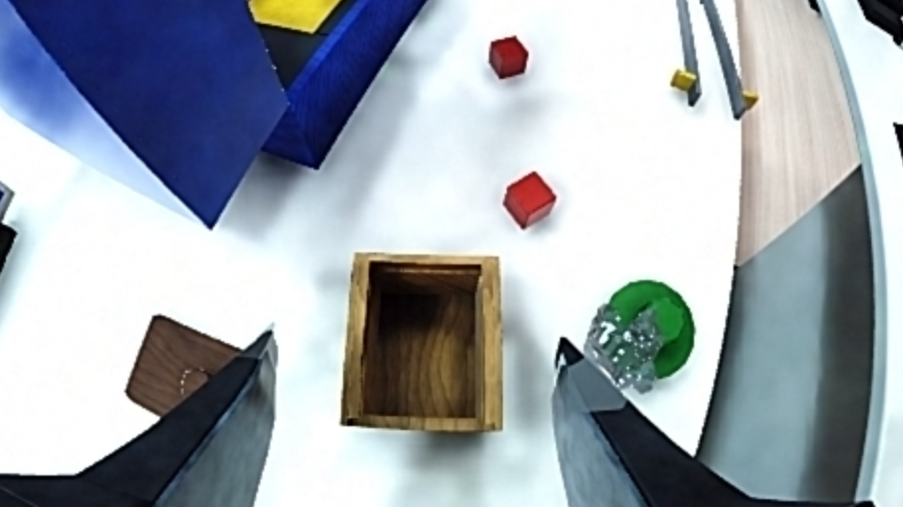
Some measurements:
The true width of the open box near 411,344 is 46 mm.
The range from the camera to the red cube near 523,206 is 173 mm.
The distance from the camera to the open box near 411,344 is 156 mm.
